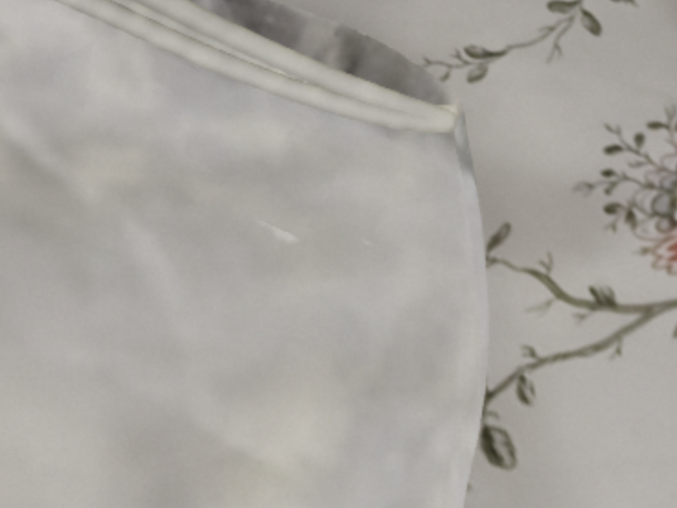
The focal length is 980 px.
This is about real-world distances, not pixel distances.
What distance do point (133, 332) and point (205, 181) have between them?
2.7 cm

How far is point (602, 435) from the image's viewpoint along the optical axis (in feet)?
0.669

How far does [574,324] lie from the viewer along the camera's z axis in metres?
0.211

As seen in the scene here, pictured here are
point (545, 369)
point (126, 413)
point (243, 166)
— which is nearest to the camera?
point (126, 413)

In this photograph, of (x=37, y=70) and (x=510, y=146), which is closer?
(x=37, y=70)

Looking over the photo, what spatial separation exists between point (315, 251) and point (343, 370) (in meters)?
0.017

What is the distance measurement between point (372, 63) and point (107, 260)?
0.086 m

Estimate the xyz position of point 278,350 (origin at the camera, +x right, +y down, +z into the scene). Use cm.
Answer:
(-0.8, 1.2, 12.7)

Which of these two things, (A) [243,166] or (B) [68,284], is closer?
(B) [68,284]

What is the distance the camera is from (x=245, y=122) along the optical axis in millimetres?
141

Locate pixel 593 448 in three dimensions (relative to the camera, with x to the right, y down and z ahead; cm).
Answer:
(5.3, 4.1, 20.4)

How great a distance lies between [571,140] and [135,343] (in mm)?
136

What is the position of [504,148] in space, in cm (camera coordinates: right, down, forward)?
(3.8, -2.4, 22.6)

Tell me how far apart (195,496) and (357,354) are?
3.3cm

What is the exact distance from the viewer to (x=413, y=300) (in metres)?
0.144

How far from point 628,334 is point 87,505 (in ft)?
0.446

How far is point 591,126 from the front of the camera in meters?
0.222

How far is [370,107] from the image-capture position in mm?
147

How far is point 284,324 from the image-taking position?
0.130 meters

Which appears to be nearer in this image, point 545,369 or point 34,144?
point 34,144

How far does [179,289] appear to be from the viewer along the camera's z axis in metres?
0.124

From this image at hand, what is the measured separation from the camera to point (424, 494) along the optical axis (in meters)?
0.137

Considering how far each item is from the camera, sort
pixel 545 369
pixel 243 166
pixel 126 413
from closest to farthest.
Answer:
pixel 126 413 < pixel 243 166 < pixel 545 369
